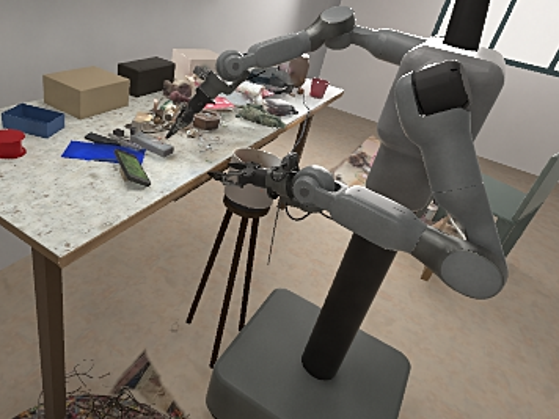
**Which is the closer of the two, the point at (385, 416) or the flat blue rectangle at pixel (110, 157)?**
flat blue rectangle at pixel (110, 157)

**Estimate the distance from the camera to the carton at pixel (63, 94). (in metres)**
1.36

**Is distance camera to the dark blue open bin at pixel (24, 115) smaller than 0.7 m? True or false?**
False.

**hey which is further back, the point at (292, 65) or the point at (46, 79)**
point at (292, 65)

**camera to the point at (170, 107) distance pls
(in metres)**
1.57

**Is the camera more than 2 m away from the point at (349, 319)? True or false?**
False.

